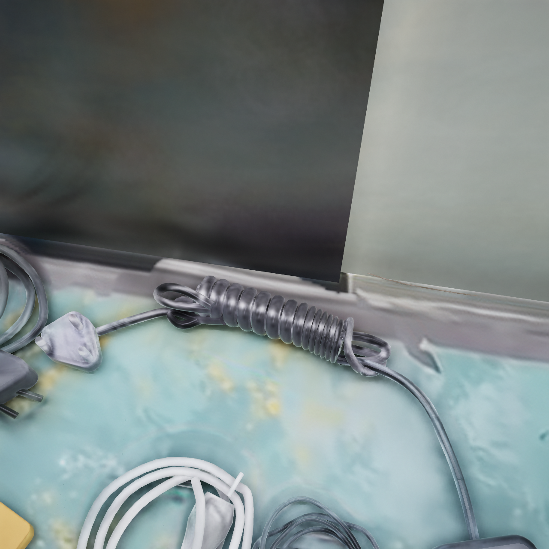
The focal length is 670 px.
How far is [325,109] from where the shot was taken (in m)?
0.276

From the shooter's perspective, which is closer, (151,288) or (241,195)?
(241,195)

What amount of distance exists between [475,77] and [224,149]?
0.385 ft

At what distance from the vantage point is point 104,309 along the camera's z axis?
416mm

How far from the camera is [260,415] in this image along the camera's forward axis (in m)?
0.383

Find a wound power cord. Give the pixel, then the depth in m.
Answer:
[74,344], 0.389 m

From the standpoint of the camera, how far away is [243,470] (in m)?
0.370

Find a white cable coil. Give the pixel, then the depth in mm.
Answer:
[206,528], 337 mm

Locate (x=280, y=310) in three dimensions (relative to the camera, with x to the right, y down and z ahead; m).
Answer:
(0.004, 0.021, 0.385)

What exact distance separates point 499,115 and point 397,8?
6.8 cm

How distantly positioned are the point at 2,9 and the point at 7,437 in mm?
237

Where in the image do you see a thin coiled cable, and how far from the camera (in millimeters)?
(318,517), 346 millimeters

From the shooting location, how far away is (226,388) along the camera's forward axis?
39.1 centimetres

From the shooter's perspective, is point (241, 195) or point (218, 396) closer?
point (241, 195)

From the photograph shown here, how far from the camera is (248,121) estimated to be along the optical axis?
292mm

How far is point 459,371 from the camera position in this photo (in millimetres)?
392

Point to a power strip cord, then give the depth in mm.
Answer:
(427, 403), 369 mm

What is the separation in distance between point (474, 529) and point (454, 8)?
250mm

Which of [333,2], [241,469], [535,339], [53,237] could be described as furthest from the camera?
[53,237]

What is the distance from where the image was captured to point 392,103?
0.908 feet

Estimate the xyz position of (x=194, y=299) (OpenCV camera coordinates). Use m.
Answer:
(-0.047, 0.015, 0.388)
